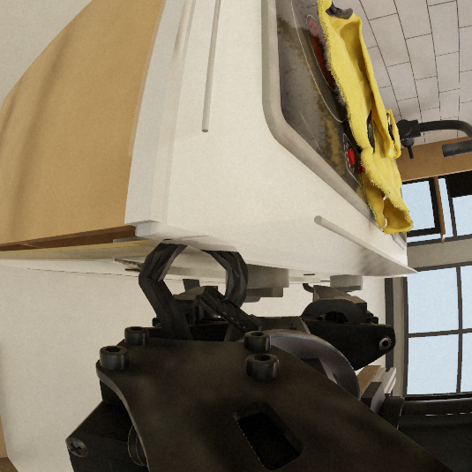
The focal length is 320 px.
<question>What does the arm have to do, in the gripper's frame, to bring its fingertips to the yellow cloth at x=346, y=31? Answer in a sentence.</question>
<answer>The hand-frame displacement from the fingertips to the yellow cloth at x=346, y=31 is 2.9 inches to the right, 8.3 inches up and 2.0 inches forward.</answer>
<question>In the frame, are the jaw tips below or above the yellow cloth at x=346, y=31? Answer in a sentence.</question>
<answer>In the frame, the jaw tips are below the yellow cloth at x=346, y=31.</answer>
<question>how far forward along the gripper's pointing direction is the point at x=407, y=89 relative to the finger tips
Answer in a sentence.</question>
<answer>The point at x=407, y=89 lies ahead of the gripper tips, along the gripper axis, by 10.1 inches.</answer>
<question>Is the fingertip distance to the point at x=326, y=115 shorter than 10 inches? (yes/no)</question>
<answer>yes</answer>
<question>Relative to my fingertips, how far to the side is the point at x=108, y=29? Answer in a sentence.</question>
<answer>The horizontal offset in the image from the tool tip to the point at x=108, y=29 is 5.0 inches to the left.</answer>
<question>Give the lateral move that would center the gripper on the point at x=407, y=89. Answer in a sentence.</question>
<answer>The side-to-side move that centers the gripper on the point at x=407, y=89 is 9.2 inches to the right.</answer>
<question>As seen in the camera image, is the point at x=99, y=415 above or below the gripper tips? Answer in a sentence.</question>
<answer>The point at x=99, y=415 appears below the gripper tips in the camera image.</answer>
